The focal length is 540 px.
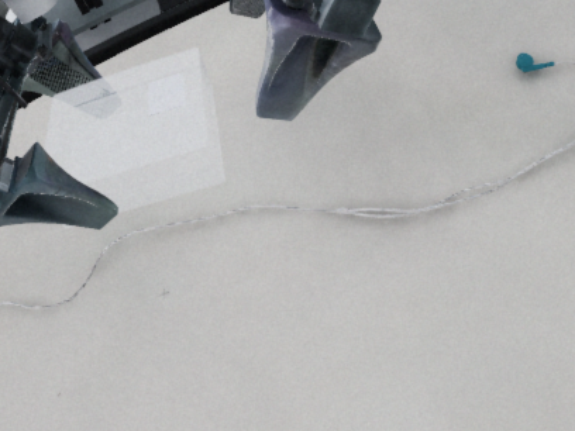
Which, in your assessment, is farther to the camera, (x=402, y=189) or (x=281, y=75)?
(x=402, y=189)

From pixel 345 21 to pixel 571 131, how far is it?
24.3 centimetres

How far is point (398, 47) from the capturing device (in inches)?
17.90

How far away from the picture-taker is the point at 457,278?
12.71 inches

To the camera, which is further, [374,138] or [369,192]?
[374,138]

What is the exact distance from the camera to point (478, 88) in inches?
15.93

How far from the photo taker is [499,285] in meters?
0.312

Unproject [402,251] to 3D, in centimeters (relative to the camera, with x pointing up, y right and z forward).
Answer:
(-2.4, 7.4, 34.4)

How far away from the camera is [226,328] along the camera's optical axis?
0.346m

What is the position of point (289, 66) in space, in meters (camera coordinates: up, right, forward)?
(0.071, 0.000, 0.250)

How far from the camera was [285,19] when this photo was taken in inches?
8.22

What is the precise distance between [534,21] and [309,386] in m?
0.372

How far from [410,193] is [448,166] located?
0.116ft

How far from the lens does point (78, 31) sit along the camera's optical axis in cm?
60.9

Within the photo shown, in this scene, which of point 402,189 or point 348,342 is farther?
point 402,189

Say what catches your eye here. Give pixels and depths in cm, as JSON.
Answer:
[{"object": "clear case", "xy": [161, 131], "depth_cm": 29.7}]

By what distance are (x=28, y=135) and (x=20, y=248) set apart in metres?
0.148

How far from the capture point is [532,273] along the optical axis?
12.19 inches
